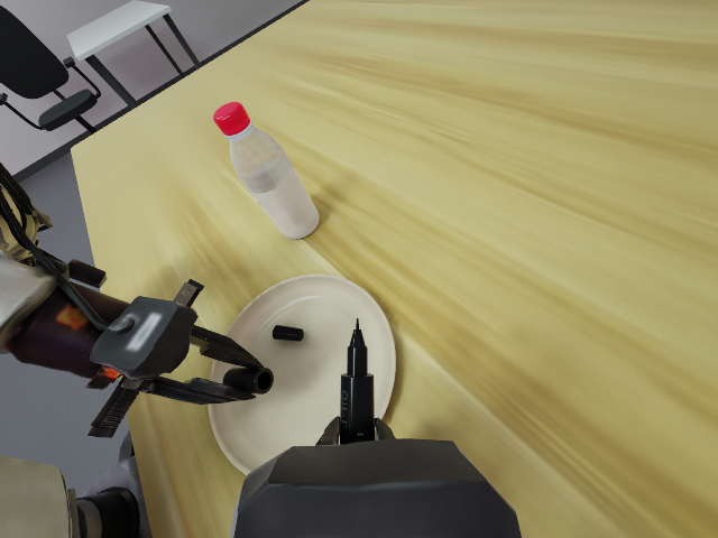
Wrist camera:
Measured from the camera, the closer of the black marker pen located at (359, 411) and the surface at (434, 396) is the black marker pen located at (359, 411).
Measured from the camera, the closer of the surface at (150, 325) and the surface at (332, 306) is the surface at (150, 325).
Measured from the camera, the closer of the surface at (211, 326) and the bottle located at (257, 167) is the bottle located at (257, 167).
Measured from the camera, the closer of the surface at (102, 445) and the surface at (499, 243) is the surface at (499, 243).
